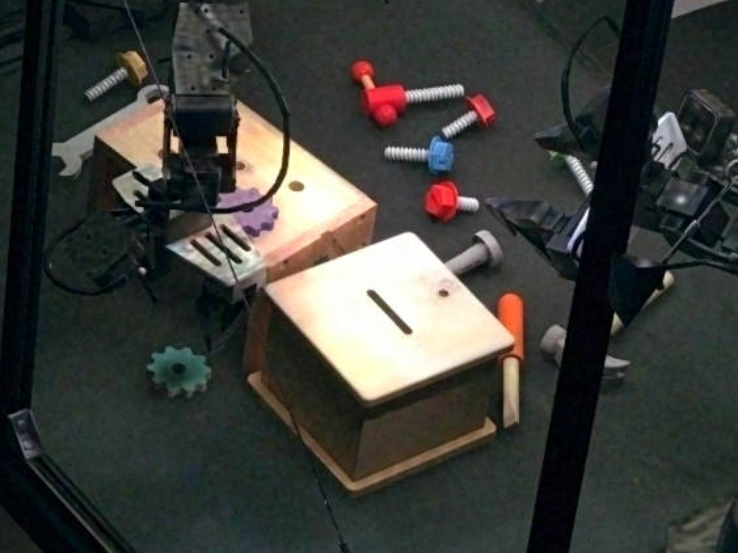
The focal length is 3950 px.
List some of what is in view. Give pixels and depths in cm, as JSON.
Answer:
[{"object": "blue headed toy screw", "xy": [443, 161], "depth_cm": 346.5}, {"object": "orange handled screwdriver", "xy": [511, 319], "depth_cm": 332.4}, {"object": "yellow screw", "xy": [133, 66], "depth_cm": 349.4}, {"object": "wooden box", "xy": [358, 378], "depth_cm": 311.3}, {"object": "red headed screw", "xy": [450, 201], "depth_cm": 341.9}, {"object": "grey bolt", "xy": [484, 254], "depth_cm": 337.9}]

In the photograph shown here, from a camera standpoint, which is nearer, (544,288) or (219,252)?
(219,252)

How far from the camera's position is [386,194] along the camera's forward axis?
136.00 inches

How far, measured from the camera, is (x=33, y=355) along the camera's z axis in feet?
10.169

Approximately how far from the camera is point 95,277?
3.059 metres

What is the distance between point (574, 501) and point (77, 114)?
1047 mm

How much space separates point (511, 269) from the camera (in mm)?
3402

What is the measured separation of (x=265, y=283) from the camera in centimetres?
311.8

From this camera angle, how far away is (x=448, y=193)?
11.219ft

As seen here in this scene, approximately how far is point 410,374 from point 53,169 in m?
0.463

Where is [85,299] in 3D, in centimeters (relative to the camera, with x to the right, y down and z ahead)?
(-23.8, 1.9, 330.9)

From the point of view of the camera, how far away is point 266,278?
3.184 meters

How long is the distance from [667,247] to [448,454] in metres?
0.349

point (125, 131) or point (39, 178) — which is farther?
point (125, 131)

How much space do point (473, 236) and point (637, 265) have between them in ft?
3.188

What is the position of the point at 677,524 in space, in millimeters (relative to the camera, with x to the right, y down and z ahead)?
(246, 198, 3151)

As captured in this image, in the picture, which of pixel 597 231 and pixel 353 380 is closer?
pixel 597 231

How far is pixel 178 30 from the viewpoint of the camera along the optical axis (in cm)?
308.1
